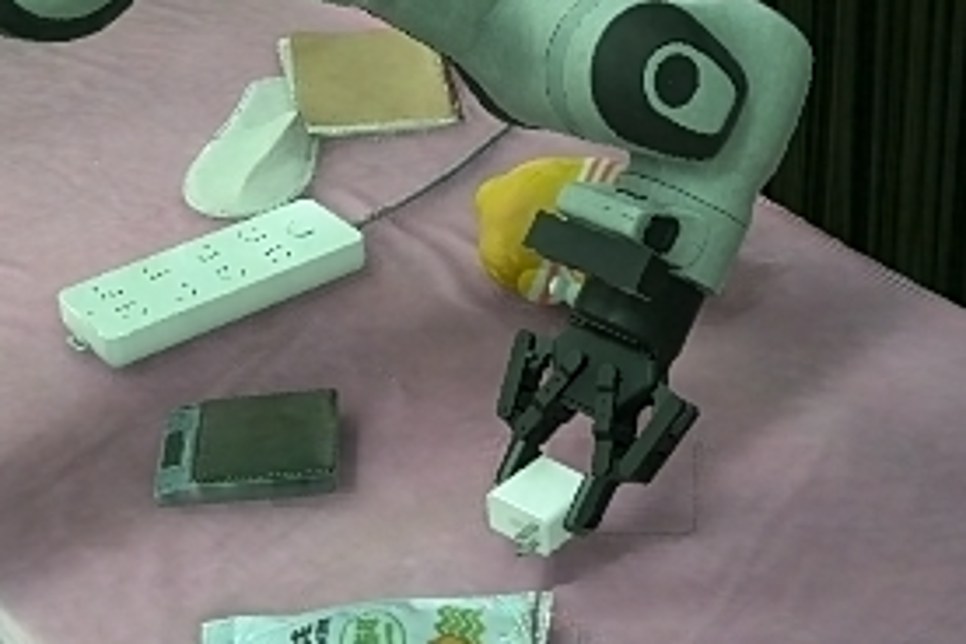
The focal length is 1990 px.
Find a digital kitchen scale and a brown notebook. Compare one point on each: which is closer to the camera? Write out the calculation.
Digital kitchen scale: pixel (246, 442), depth ~ 136.9 cm
Brown notebook: pixel (337, 64), depth ~ 192.4 cm
Depths: 136.9 < 192.4
Closer to the camera: digital kitchen scale
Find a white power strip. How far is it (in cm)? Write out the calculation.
Position in the image: (141, 323)
Edge pixels: (70, 337), (360, 221)
Span in the image = sqrt((360 - 70)**2 + (337 - 221)**2) = 312 px
Physical span ~ 25.3 cm
Distance = focal length * physical span / span in the image = 1990 * 25.3 / 312 = 161.4 cm
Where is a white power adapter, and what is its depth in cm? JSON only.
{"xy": [533, 516], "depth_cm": 122.0}
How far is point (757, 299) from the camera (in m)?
1.544
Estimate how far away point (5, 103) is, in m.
1.903
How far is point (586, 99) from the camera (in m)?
1.179
